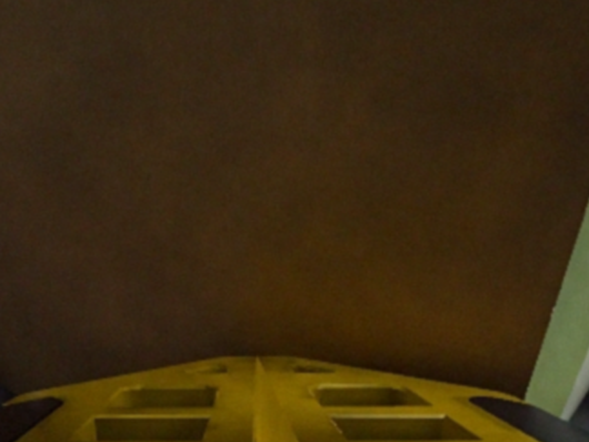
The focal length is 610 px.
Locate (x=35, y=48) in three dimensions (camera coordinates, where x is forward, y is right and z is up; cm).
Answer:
(8.9, -3.9, 2.6)

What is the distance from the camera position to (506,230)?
6.5 centimetres

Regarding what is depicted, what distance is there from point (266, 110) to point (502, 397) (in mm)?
41

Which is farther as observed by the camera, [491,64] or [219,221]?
[219,221]

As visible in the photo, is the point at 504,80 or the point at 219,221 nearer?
the point at 504,80

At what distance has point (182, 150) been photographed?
0.082m

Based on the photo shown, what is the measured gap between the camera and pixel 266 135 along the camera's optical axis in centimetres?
7.5

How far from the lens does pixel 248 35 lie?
7.1 centimetres

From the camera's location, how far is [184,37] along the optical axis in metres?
0.075

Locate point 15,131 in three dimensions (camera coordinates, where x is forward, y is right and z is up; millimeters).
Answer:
(99, -47, 15)

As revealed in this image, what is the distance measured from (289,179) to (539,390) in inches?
2.78

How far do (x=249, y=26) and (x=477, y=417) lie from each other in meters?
0.047

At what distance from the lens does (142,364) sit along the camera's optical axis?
10.7 centimetres

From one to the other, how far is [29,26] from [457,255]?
68 millimetres

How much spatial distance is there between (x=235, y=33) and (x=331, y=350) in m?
0.043

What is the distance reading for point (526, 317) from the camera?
0.068 m

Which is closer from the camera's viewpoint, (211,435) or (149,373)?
(211,435)

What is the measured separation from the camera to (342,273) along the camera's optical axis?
7.7cm

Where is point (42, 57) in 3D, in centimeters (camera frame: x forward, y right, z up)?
(8.9, -3.8, 2.4)

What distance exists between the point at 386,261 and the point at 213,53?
0.032 metres

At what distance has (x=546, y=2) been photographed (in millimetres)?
55
